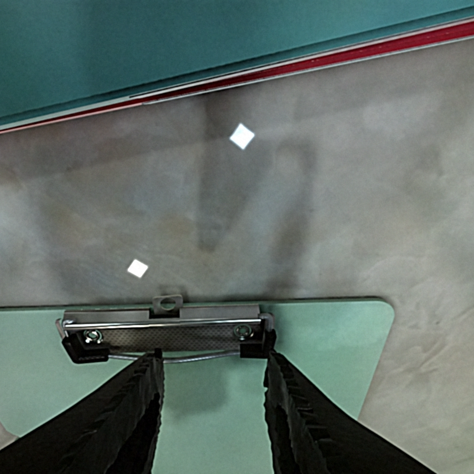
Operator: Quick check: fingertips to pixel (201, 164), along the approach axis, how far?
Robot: 3.2 cm
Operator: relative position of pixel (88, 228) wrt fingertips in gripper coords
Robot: 5.2 cm left / 3.9 cm up / 3.5 cm forward
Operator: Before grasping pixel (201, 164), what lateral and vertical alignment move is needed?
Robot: 0.5 cm left / 6.4 cm up
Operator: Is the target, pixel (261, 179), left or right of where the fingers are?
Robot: Right
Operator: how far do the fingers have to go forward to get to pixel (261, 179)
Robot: 3.3 cm
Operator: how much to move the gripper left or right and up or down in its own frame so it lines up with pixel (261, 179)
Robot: 1.8 cm right / 5.9 cm up
